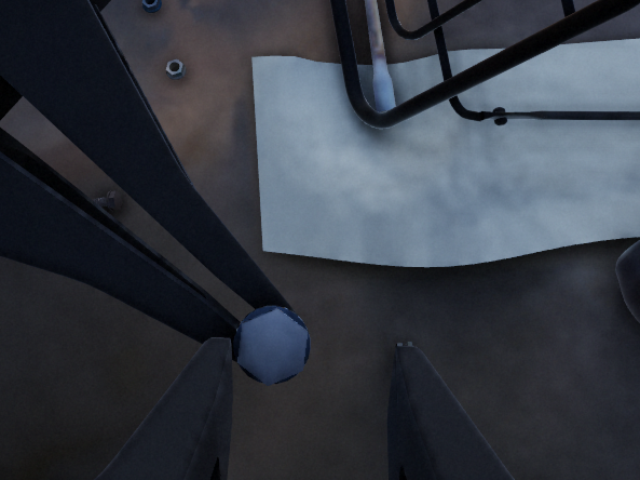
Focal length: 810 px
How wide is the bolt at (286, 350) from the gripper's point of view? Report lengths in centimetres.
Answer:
1.2 cm.
